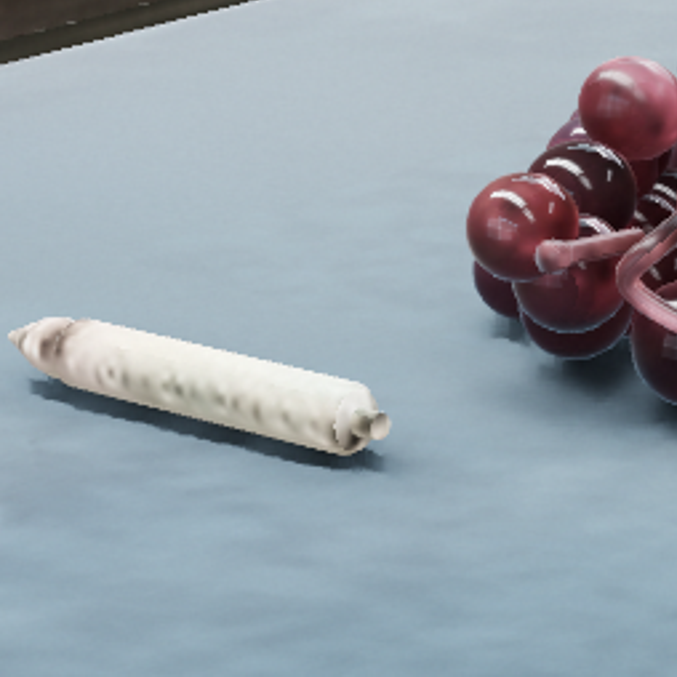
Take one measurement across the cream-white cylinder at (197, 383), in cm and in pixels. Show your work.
Actual size ≈ 1.2 cm
Edges: (190, 415), (207, 346)
Apparent size = sqrt((207 - 190)^2 + (415 - 346)^2) = 71 px
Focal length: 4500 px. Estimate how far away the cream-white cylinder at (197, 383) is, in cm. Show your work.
Depth = focal length * actual size / apparent size = 4500 * 1.2 / 71 = 76.1 cm
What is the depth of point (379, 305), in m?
0.86
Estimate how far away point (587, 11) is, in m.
1.10
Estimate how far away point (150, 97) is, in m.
1.04
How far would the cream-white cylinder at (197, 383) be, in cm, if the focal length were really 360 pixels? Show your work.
Depth = focal length * actual size / apparent size = 360 * 1.2 / 71 = 6.1 cm
